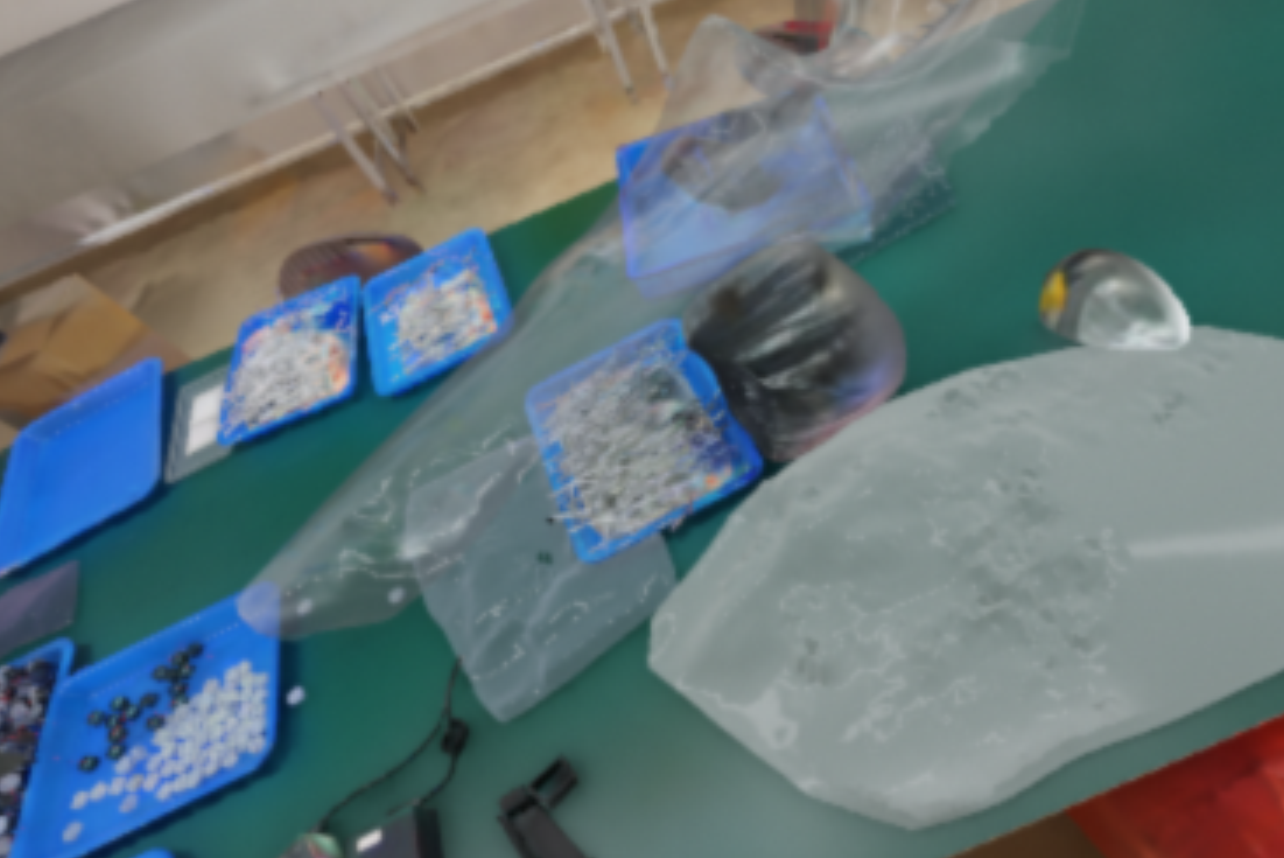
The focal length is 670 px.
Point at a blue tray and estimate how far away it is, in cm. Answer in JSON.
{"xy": [106, 684], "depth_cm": 92.4}
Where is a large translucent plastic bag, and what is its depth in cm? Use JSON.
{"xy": [893, 607], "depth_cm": 69.1}
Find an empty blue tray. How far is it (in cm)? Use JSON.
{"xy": [124, 418], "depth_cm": 128.1}
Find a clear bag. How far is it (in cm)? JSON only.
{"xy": [701, 197], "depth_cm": 84.1}
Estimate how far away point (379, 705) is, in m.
0.81
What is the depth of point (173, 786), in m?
0.81
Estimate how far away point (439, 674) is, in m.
0.82
